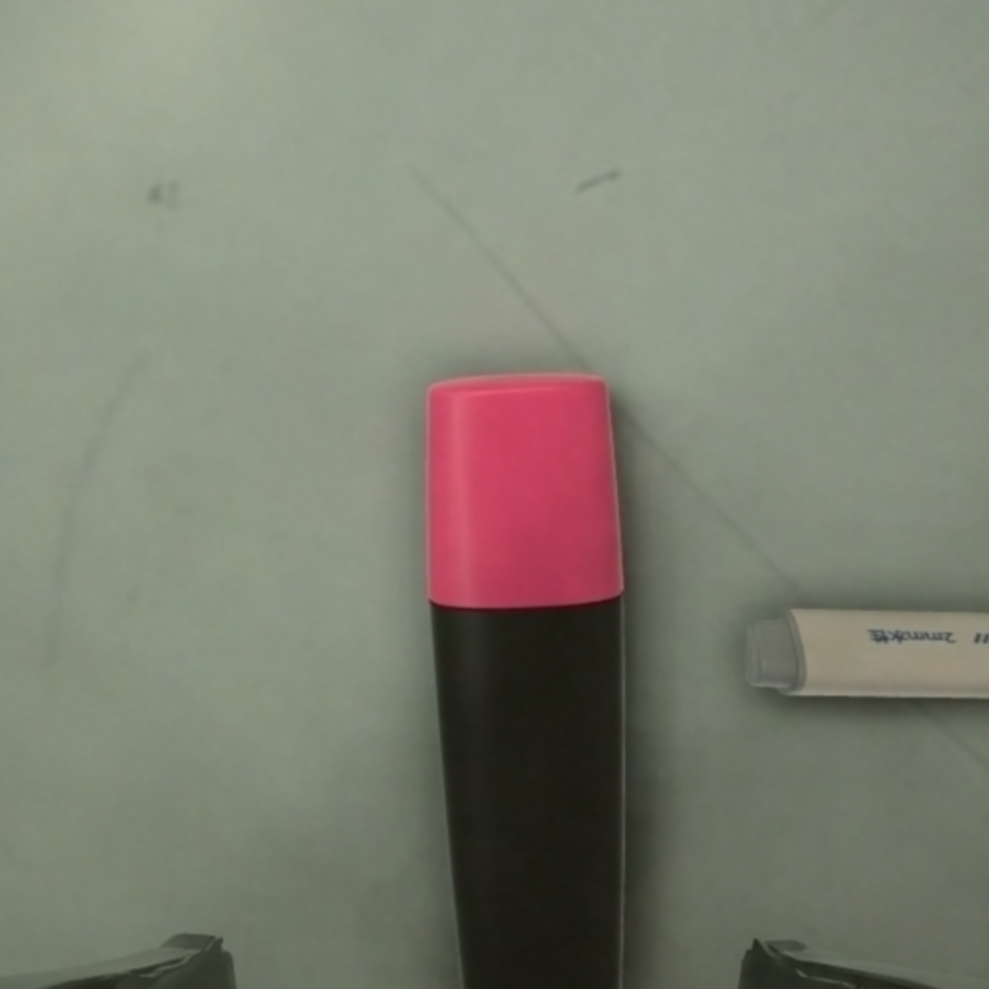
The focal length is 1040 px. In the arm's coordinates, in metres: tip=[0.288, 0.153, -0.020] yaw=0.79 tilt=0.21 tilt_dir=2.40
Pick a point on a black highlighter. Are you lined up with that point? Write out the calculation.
Black highlighter: at (517, 897)
Where the gripper would land: (494, 775)
Offset right in the picture ≈ 0.004 m
Offset up in the picture ≈ -0.020 m
Picture right, in the arm's axes = (cos(yaw), sin(yaw)) = (cos(0.79), sin(0.79)) = (0.704, 0.710)
Picture up, in the arm's axes = (-sin(yaw), cos(yaw)) = (-0.710, 0.704)
Move = offset right × picture right + offset up × picture up = 0.004 × (0.704, 0.710) + (-0.020) × (-0.710, 0.704) = (0.017, -0.011) m
Goal = tip + move = (0.288, 0.153) + (0.017, -0.011) = (0.305, 0.142) m
Length of the move = √(0.017² + (-0.011)²) = 0.02025 m
Lined up (within 0.02 m)? 0.02025 ≥ 0.02, so no
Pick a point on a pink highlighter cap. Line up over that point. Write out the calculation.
Pink highlighter cap: at (484, 456)
Where the gripper would land: (494, 775)
Offset right in the picture ≈ -0.001 m
Offset up in the picture ≈ 0.047 m
Picture right, in the arm's axes = (cos(yaw), sin(yaw)) = (cos(0.79), sin(0.79)) = (0.704, 0.710)
Picture up, in the arm's axes = (-sin(yaw), cos(yaw)) = (-0.710, 0.704)
Move = offset right × picture right + offset up × picture up = -0.001 × (0.704, 0.710) + 0.047 × (-0.710, 0.704) = (-0.034, 0.032) m
Goal = tip + move = (0.288, 0.153) + (-0.034, 0.032) = (0.254, 0.185) m
Length of the move = √((-0.034)² + 0.032²) = 0.047 m
Lined up already (within 0.02 m)? 0.047 ≥ 0.02, so no
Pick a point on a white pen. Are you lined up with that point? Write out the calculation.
White pen: at (934, 660)
Where the gripper would land: (494, 775)
Offset right in the picture ≈ 0.064 m
Offset up in the picture ≈ 0.017 m
Picture right, in the arm's axes = (cos(yaw), sin(yaw)) = (cos(0.79), sin(0.79)) = (0.704, 0.710)
Picture up, in the arm's axes = (-sin(yaw), cos(yaw)) = (-0.710, 0.704)
Move = offset right × picture right + offset up × picture up = 0.064 × (0.704, 0.710) + 0.017 × (-0.710, 0.704) = (0.033, 0.057) m
Goal = tip + move = (0.288, 0.153) + (0.033, 0.057) = (0.321, 0.210) m
Length of the move = √(0.033² + 0.057²) = 0.066 m
Lined up (within 0.02 m)? 0.066 ≥ 0.02, so no
